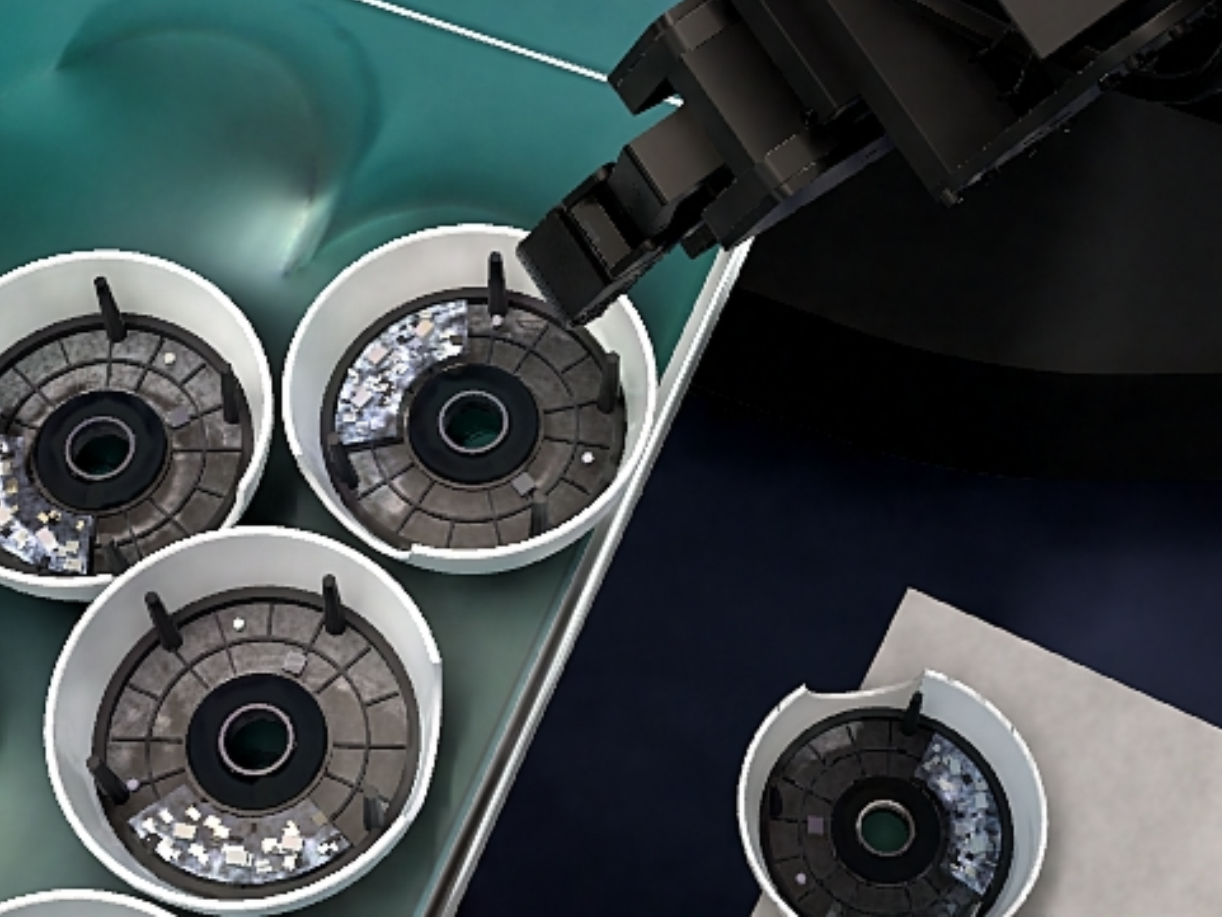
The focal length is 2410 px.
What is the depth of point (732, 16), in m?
0.574
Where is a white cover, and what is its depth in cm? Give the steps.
Pixel: (410, 445)
Opposite edges: (315, 301), (617, 499)
Size in the image = √((617 − 315)² + (499 − 301)²) = 361 px
Real size ≈ 12.1 cm
Distance = focal length × real size / size in the image = 2410 × 12.1 / 361 = 80.8 cm
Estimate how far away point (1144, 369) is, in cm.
134.0
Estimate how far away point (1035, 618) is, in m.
1.545
